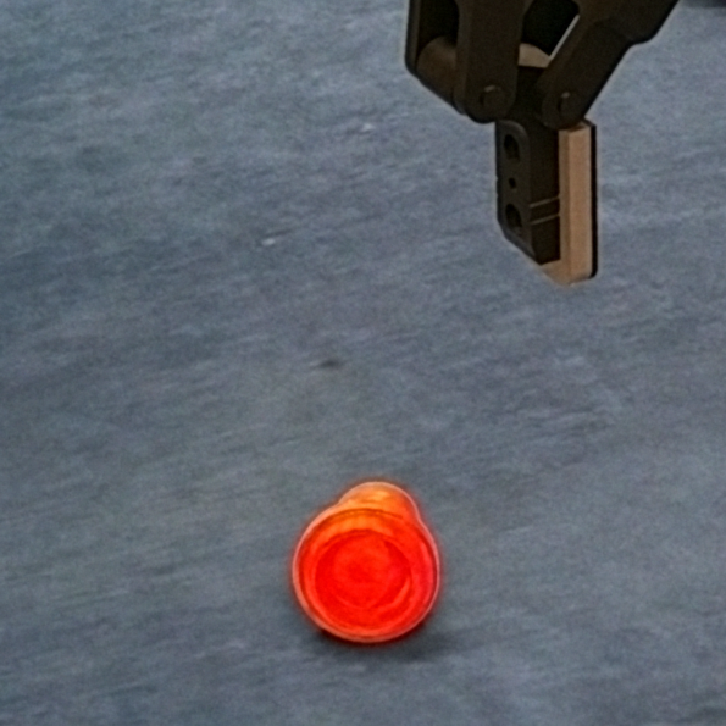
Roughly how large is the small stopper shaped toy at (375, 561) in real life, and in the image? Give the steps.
Real span ≈ 3.2 cm
Opposite edges: (300, 601), (429, 534)
Span in pixels = √((429 - 300)² + (601 - 534)²) = 145 px
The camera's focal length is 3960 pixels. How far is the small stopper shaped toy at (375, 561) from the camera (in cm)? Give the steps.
Distance = focal length · real span / span in pixels = 3960 · 3.2 / 145 = 87.4 cm
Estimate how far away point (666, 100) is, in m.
1.093
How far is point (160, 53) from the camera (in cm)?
112.3
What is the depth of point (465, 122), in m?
1.082
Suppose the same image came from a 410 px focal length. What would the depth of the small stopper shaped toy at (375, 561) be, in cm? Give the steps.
Distance = focal length · real span / span in pixels = 410 · 3.2 / 145 = 9.0 cm
